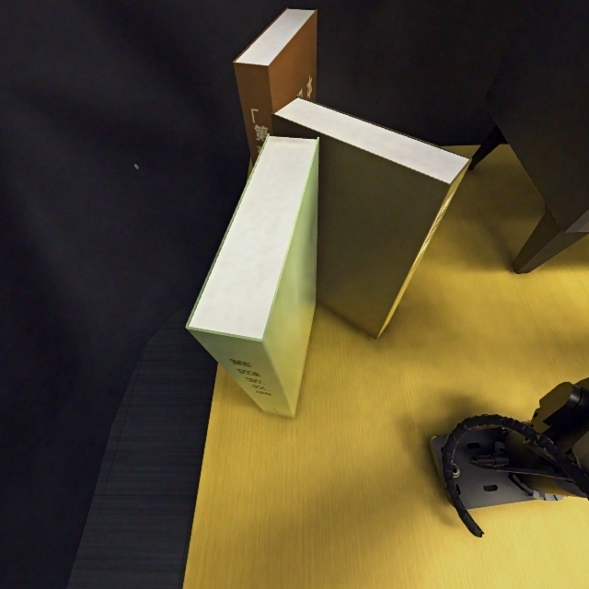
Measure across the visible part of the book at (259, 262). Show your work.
Actual size ≈ 18.9 cm
Endpoints: (238, 383), (283, 137)
Size in the image = √((283 − 238)² + (383 − 137)²) = 250 px
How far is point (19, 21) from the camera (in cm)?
43.6
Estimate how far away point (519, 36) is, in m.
0.424
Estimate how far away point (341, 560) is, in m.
0.297
